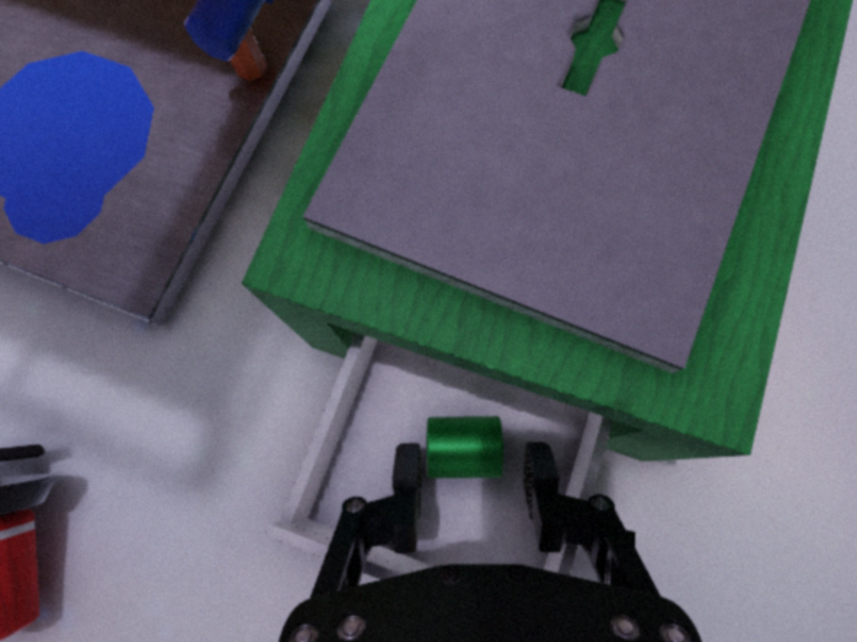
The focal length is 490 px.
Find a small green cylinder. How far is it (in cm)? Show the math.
Location: (469, 448)
Opposite edges: (426, 447), (503, 447)
Size in the image = 503 - 426 = 77 px
Actual size ≈ 2.7 cm
Depth = focal length · actual size / size in the image = 490 · 2.7 / 77 = 17.2 cm
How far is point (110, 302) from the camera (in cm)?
20.9
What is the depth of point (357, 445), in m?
0.195
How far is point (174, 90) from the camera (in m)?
0.230
